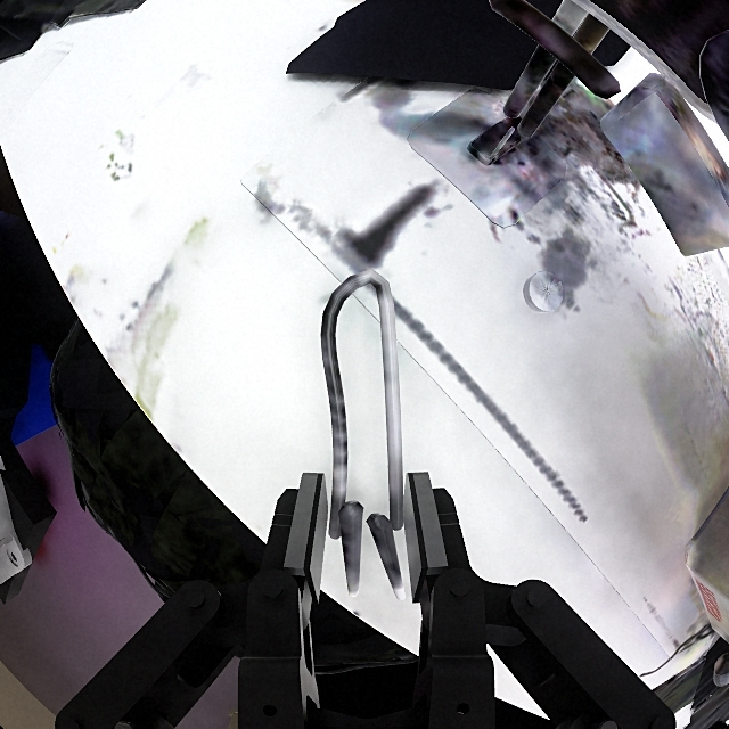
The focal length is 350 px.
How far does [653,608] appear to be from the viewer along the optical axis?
0.544 ft

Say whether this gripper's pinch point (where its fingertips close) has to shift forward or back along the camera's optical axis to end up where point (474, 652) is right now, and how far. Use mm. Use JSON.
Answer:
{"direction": "back", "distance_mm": 54}

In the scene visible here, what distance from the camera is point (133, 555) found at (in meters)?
0.555

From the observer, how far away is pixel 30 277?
66.7cm

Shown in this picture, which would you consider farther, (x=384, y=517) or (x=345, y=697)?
(x=345, y=697)

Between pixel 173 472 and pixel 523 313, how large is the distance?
1.813ft

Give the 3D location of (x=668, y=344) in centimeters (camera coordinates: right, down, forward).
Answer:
(17.8, -1.2, 15.4)

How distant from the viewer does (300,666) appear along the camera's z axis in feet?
0.161

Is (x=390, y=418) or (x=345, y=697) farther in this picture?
(x=345, y=697)

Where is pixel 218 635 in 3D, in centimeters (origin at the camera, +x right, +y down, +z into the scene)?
(-3.5, 6.5, 6.3)

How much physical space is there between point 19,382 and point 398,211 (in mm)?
935

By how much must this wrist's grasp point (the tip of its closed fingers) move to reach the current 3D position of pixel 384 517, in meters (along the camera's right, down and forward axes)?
(0.007, 0.010, 0.013)

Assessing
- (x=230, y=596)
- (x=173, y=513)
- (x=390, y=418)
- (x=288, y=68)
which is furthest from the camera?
(x=173, y=513)

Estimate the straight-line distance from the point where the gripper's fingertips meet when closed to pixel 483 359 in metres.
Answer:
0.089

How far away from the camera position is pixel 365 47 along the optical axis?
143 millimetres

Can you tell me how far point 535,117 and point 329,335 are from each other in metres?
0.130

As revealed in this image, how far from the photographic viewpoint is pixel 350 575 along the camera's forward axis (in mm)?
121

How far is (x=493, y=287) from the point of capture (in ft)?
0.510

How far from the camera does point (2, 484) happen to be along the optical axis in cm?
14.9

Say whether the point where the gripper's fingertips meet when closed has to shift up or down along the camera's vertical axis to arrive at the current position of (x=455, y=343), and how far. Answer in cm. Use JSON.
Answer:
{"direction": "up", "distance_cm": 5.5}

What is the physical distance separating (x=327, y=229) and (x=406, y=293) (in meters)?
0.047

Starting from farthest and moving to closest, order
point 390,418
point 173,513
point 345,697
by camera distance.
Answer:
point 345,697 → point 173,513 → point 390,418

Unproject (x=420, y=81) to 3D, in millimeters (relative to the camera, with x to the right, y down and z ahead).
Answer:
(31, -155, 148)

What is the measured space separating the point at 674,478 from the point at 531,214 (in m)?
0.191

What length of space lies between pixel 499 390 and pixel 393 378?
6.7cm

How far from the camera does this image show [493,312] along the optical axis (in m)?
0.156
